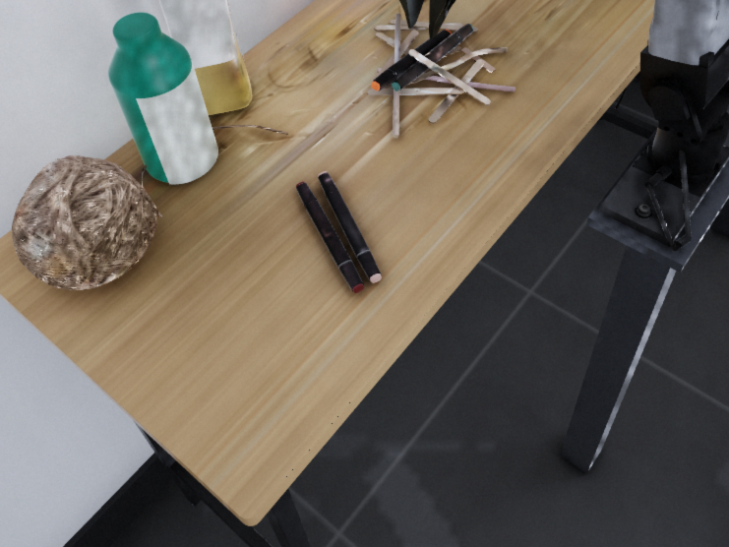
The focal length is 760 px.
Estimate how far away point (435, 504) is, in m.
1.301
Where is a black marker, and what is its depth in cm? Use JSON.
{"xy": [338, 209], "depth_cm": 77.6}
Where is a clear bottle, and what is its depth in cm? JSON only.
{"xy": [203, 30], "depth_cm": 81.2}
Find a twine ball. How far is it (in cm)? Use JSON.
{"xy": [85, 240], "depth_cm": 68.6}
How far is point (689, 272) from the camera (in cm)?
156.4
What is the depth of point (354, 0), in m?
1.037
